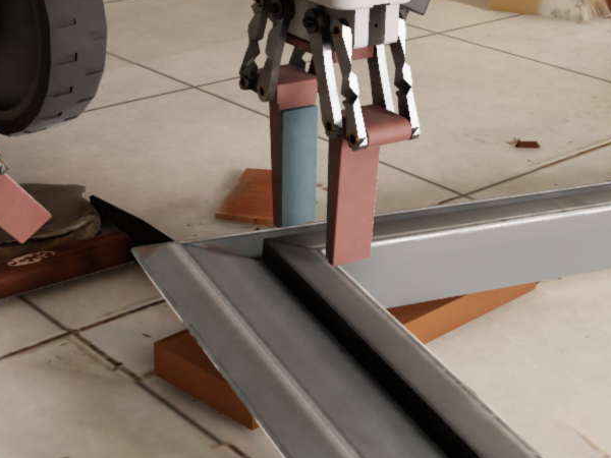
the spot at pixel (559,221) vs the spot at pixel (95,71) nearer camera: spot at pixel (559,221)
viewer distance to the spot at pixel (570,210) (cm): 62
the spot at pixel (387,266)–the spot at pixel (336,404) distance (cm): 13
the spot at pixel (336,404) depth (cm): 46
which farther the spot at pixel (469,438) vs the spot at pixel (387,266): spot at pixel (387,266)
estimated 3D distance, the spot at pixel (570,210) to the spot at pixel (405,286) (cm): 10
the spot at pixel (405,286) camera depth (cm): 59
